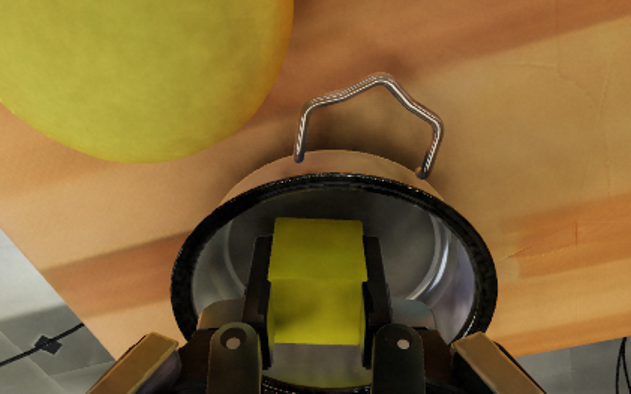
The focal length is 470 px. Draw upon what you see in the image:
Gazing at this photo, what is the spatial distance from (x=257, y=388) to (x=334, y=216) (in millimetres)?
69

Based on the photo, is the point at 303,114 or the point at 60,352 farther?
the point at 60,352

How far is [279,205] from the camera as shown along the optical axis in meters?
0.159

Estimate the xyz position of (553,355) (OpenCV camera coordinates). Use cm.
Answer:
(55.6, 37.1, 109.4)

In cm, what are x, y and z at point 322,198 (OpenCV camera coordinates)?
(0.3, 0.0, 15.7)

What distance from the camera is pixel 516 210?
0.529 ft

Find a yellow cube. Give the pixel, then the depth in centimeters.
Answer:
(319, 250), 14.4 centimeters

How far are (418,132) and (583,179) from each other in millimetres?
59

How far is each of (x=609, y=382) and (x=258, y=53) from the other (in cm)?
137.7

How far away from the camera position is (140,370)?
0.353ft

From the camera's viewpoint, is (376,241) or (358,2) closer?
(358,2)

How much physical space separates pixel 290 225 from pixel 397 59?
0.203ft

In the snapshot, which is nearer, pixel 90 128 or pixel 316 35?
pixel 90 128

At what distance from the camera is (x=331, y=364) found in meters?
0.183

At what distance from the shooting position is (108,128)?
83mm

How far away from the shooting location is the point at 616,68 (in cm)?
13.3

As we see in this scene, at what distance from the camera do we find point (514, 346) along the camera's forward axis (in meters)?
0.201

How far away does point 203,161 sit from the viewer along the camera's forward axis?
0.152 m
